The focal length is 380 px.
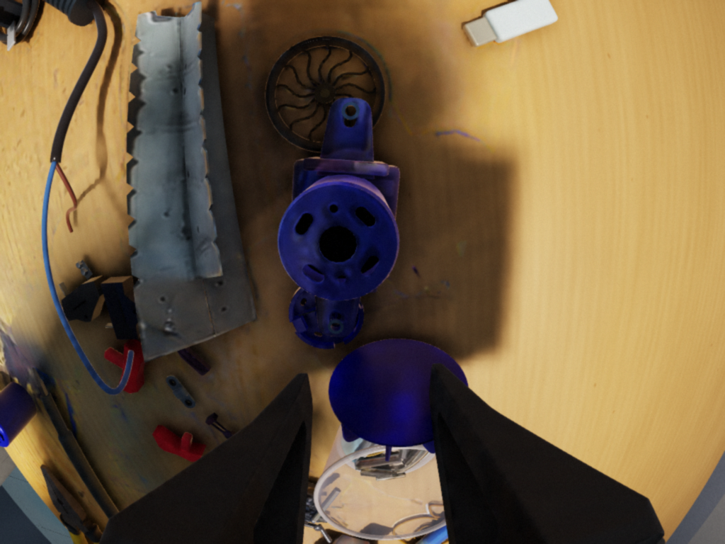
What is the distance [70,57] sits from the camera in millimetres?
104

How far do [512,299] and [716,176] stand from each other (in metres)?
0.132

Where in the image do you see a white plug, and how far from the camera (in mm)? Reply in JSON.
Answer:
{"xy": [536, 10], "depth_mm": 99}

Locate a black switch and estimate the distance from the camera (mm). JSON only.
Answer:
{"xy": [85, 295], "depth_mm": 128}

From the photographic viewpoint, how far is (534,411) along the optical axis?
0.162m

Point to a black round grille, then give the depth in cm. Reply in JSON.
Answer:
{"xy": [328, 94], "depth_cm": 11.5}

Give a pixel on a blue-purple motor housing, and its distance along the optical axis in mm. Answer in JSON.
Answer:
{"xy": [339, 191], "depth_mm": 83}

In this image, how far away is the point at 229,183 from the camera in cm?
12.3

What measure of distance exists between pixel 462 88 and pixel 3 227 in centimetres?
21.7

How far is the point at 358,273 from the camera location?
8.9cm

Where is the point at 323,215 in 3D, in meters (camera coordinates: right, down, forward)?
(-0.009, -0.013, 0.084)

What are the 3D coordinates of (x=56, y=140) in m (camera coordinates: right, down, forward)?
(-0.094, -0.041, 0.084)

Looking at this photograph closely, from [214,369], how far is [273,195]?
0.079 m

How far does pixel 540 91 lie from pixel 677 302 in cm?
13.1

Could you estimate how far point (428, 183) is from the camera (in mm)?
127

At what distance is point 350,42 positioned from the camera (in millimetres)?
107

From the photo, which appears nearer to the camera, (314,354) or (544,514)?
(544,514)

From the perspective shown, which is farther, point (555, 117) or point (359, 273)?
point (555, 117)

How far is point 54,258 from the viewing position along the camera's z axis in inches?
5.17

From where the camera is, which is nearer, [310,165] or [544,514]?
[544,514]

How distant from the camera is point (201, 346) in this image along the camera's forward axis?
5.74 inches
